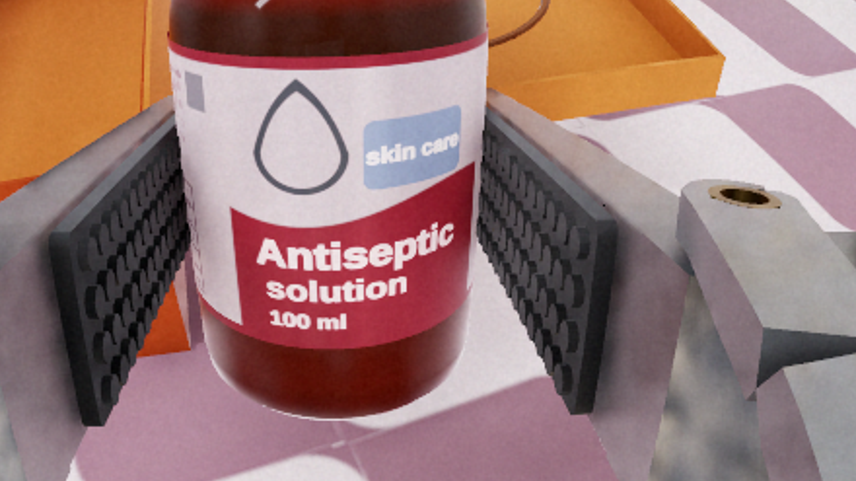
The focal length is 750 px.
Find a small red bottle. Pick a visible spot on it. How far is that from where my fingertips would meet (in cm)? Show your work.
Where the fingertips would meet: pixel (331, 149), depth ~ 13.3 cm
Small red bottle: pixel (390, 73), depth ~ 8.7 cm
Ahead = object depth - fingertip depth = 8.7 - 13.3 = -4.6 cm
Right of the fingertips ~ 0.8 cm
Down from the fingertips ~ -0.2 cm
Distance = sqrt(ahead**2 + right**2 + down**2) = sqrt((-4.6)**2 + 0.8**2 + (-0.2)**2) = 4.7 cm
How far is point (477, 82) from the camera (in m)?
0.098
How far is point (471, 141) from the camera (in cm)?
10.1
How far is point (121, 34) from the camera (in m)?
0.312
